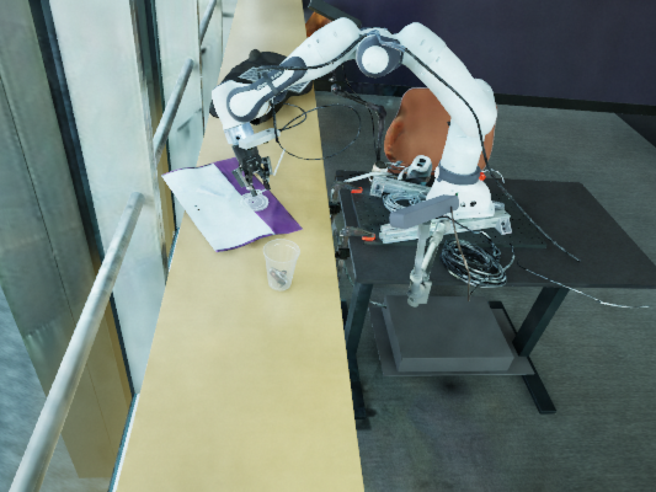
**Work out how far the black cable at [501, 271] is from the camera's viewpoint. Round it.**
About 1.5 metres.

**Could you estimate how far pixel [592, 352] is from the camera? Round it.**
About 2.3 metres.

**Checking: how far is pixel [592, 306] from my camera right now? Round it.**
About 2.6 metres.

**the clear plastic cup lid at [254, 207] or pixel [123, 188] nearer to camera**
Pixel [123, 188].

